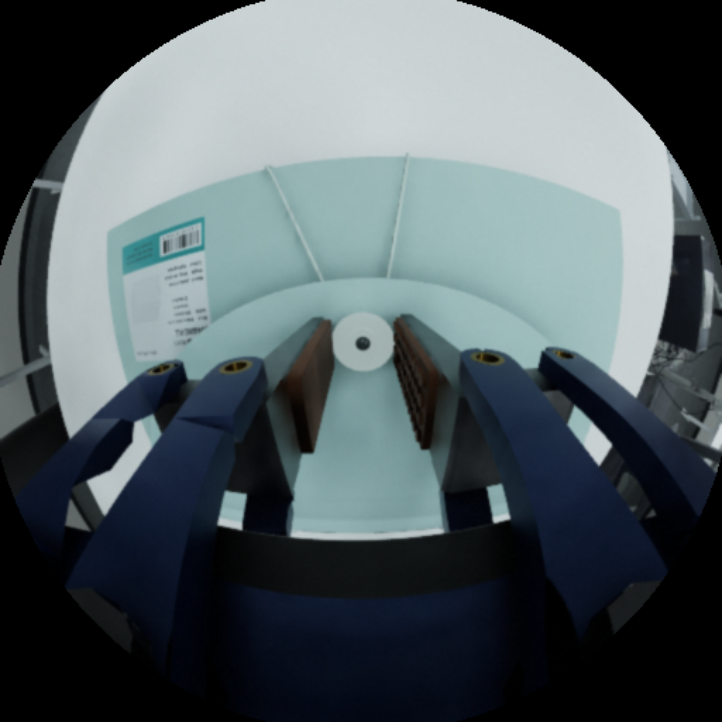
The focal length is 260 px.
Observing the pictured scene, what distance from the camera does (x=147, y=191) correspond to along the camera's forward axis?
11.7 cm

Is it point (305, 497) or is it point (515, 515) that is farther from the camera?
point (305, 497)

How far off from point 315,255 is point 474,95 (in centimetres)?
17.3

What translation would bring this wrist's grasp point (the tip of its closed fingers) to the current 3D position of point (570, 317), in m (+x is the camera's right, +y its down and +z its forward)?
(0.117, -0.017, 0.010)

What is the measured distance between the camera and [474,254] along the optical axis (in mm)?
104

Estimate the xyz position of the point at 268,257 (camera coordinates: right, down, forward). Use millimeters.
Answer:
(-42, -48, 106)

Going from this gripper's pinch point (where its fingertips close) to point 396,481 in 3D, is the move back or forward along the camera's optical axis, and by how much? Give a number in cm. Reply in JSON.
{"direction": "forward", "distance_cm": 3.9}

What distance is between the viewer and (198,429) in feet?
0.076

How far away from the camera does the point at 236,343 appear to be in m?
0.106

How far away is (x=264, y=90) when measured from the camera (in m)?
0.098

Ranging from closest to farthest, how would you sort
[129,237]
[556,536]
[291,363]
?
[556,536] < [291,363] < [129,237]

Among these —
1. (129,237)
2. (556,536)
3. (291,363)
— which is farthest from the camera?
(129,237)

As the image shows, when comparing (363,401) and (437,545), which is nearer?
(437,545)

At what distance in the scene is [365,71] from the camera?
9.5 centimetres

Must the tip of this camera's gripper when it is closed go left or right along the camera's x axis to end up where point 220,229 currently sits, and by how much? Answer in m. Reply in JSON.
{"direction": "left", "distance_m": 0.069}

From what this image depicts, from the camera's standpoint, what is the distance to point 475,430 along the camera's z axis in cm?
3.9

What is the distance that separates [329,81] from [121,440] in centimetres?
21.4

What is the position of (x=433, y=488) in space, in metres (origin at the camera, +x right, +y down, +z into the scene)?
(0.045, 0.079, 0.142)

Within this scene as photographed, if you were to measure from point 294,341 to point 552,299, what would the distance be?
0.129 meters

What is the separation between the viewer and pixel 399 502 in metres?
0.148

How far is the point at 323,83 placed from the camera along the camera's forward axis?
99 millimetres

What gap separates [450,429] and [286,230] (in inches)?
4.15

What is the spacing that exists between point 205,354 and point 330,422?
0.070m

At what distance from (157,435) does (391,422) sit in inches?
6.17

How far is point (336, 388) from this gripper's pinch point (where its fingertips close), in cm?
2.7

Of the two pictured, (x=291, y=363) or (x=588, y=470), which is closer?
(x=588, y=470)

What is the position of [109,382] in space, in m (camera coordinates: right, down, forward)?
(-0.247, 0.021, 0.166)
